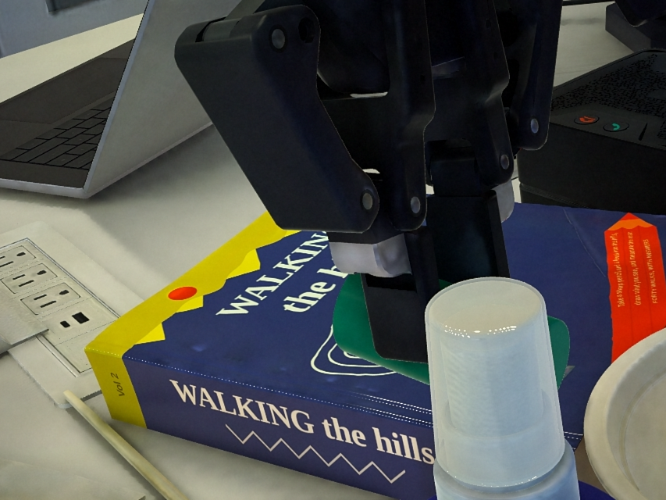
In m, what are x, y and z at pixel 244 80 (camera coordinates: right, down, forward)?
(-0.020, -0.038, 0.274)

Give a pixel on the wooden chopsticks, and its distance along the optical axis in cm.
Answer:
[158,483], 51.5 cm

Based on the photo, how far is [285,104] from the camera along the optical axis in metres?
0.274

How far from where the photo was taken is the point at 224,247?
629 mm

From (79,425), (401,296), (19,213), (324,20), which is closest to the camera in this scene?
(324,20)

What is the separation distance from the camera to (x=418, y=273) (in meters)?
0.318

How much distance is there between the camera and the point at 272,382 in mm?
505

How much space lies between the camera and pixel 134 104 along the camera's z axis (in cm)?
78.5

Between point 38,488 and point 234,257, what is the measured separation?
0.502 ft

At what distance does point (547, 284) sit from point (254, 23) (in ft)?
0.970

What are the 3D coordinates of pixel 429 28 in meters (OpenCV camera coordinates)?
(0.025, -0.057, 0.316)

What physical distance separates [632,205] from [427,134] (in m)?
0.293

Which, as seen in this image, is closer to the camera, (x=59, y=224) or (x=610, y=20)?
(x=59, y=224)

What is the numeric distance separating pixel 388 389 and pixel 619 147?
0.648 feet

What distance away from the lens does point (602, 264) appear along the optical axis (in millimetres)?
541

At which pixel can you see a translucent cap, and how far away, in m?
(477,403), 0.217 m

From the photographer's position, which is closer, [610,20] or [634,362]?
[634,362]

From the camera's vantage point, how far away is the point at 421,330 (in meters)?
0.323

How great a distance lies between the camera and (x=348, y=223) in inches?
11.52
